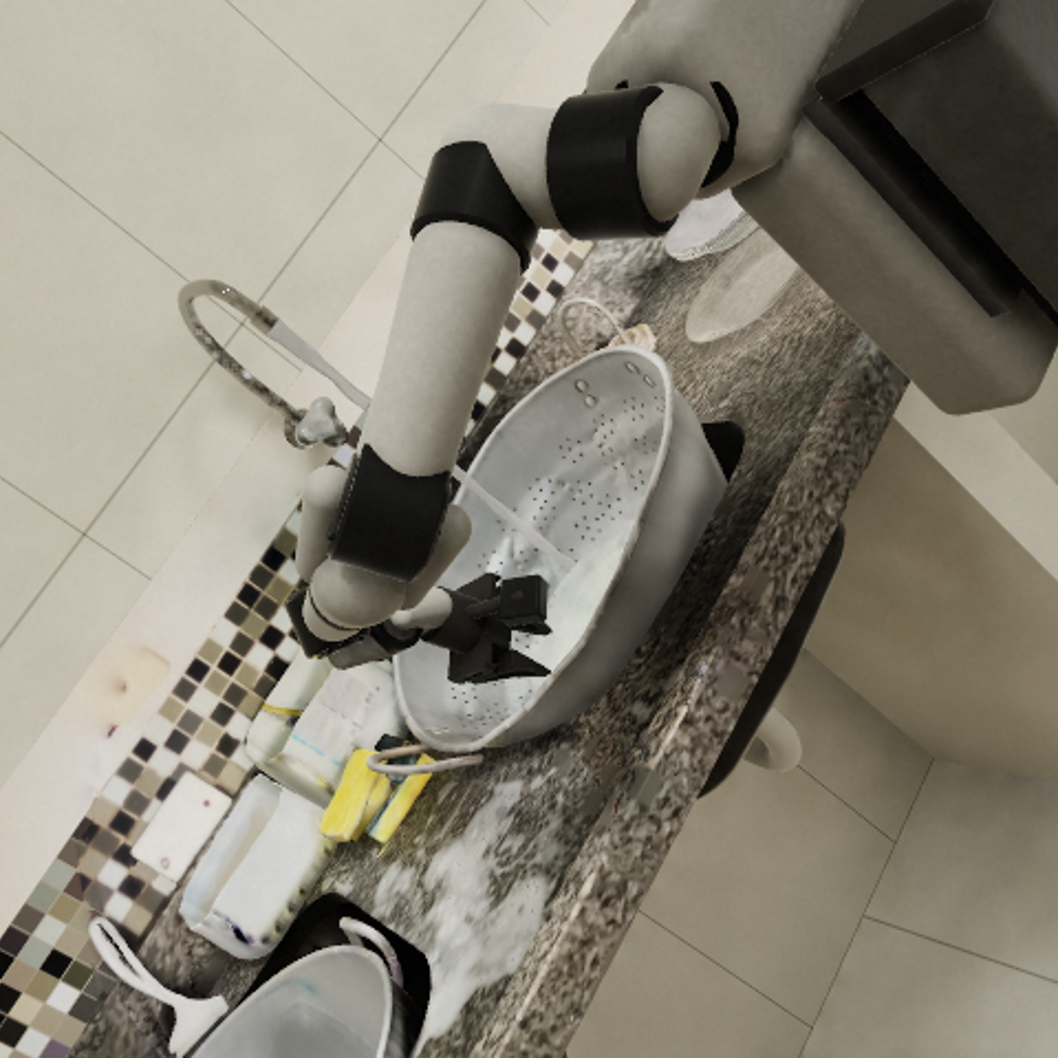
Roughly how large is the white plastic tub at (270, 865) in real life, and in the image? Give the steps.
Actual size ≈ 18.2 cm
Edges: (214, 943), (302, 797)
Size in the image = sqrt((302 - 214)^2 + (943 - 797)^2) = 170 px
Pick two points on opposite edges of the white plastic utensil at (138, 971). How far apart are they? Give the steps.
Actual size ≈ 18.9 cm
Edges: (85, 921), (204, 1033)
Size in the image = sqrt((204 - 85)^2 + (1033 - 921)^2) = 163 px
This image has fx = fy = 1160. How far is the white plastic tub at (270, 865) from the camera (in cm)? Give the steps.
Depth = focal length * actual size / size in the image = 1160 * 18.2 / 170 = 124.2 cm
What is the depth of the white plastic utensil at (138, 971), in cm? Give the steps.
Depth = focal length * actual size / size in the image = 1160 * 18.9 / 163 = 134.5 cm
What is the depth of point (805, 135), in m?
0.791
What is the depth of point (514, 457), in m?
1.475
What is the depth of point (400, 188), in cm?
158.2
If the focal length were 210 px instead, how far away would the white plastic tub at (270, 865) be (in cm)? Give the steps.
Depth = focal length * actual size / size in the image = 210 * 18.2 / 170 = 22.5 cm
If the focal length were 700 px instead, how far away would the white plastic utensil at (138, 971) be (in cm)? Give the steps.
Depth = focal length * actual size / size in the image = 700 * 18.9 / 163 = 81.2 cm
